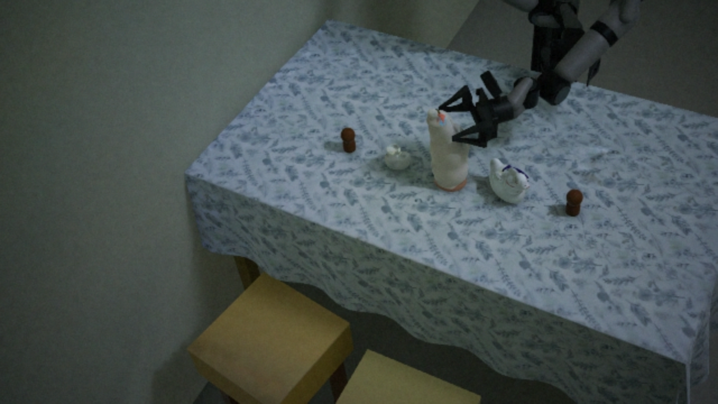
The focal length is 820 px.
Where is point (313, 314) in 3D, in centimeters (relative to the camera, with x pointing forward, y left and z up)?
(207.4, 11.5, -28.5)

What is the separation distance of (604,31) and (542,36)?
622 millimetres

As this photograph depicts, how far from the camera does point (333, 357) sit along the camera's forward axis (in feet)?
6.756

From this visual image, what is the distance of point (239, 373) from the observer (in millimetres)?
1981

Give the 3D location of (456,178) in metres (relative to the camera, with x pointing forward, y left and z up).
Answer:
(1.858, -0.220, 0.052)

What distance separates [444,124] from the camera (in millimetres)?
1765

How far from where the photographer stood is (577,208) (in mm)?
1791

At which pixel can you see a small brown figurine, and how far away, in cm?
[348,147], 199.3 cm

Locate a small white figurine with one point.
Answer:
[392, 161]

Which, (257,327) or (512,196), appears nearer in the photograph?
(512,196)

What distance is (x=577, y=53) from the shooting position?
1795 mm

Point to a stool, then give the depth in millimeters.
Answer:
(279, 347), 2019 millimeters

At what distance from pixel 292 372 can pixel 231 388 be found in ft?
0.557

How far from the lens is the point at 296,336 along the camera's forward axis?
6.680 feet

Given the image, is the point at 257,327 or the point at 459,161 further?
the point at 257,327

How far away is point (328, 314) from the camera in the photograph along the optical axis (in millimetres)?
2070

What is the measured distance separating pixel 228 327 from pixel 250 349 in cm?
9.4

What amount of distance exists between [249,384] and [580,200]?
34.64 inches

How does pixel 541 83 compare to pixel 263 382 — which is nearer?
pixel 541 83

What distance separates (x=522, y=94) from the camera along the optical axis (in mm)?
1776
